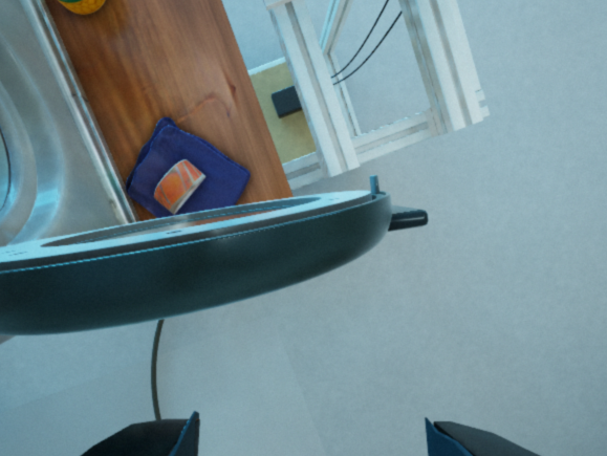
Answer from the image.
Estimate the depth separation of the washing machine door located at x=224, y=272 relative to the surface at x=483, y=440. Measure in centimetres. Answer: 3.8cm
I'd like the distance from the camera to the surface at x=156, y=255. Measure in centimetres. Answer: 9.5cm
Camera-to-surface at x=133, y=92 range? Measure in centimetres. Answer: 40.6cm
